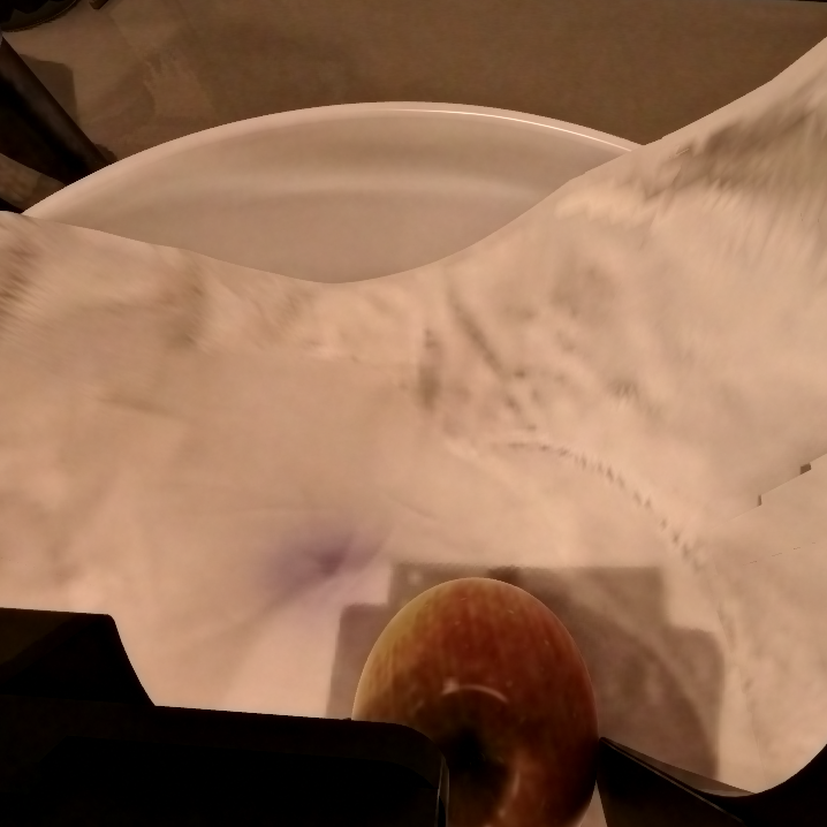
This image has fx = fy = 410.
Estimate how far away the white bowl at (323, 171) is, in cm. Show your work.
Real span ≈ 13.7 cm
Opposite edges: (57, 222), (592, 168)
Span in pixels = sqrt((592 - 57)^2 + (222 - 168)^2) = 538 px
Depth = focal length * real span / span in pixels = 410 * 13.7 / 538 = 10.4 cm
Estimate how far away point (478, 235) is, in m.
0.116
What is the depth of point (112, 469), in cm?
14.2
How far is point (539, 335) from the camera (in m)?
0.127
